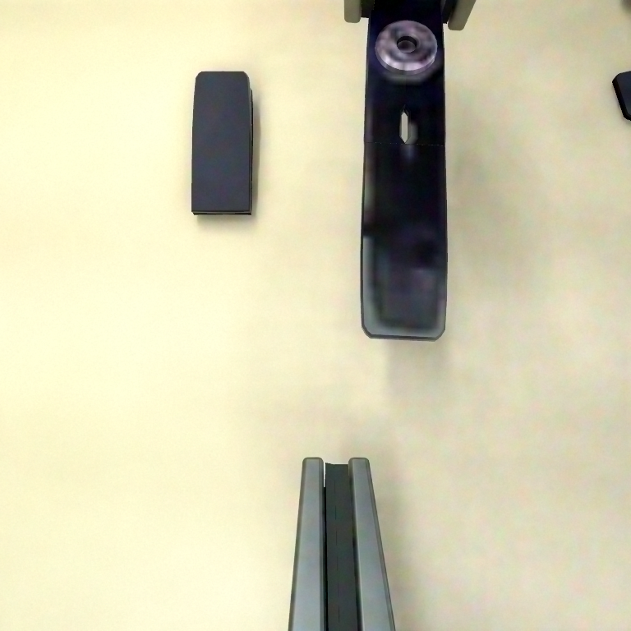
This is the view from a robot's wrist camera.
The direct distance between the black strap at pixel [229, 172] and point [384, 346] works out to 7.5 cm.
From the viewpoint of this photo, point [501, 605] is 15.6 cm away.
The range from the camera to the black strap at pixel [229, 172] is 17.5 cm.
The camera is separated from point [434, 383] by 16.9 cm.
By my estimate, point [133, 2] is 19.7 cm from the camera.
The distance separating point [624, 186] and point [133, 2] is roughly 18.7 cm.
